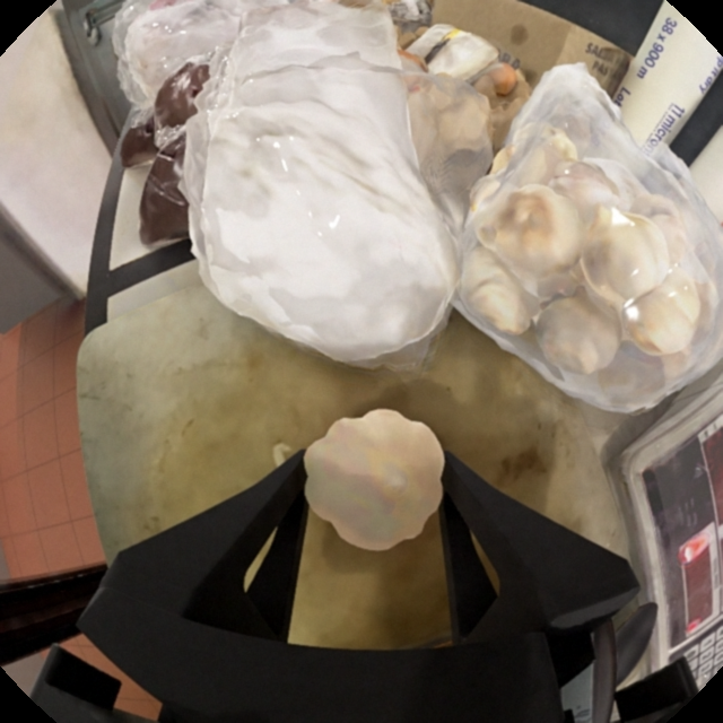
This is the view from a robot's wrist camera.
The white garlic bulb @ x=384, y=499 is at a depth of 0.080 m.
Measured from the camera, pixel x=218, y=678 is 0.025 m away.
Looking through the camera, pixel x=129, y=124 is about 0.304 m away.
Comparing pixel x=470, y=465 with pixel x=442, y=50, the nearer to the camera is pixel x=470, y=465.
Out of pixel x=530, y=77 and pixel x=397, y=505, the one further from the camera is pixel x=530, y=77.
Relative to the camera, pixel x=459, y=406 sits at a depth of 0.164 m.
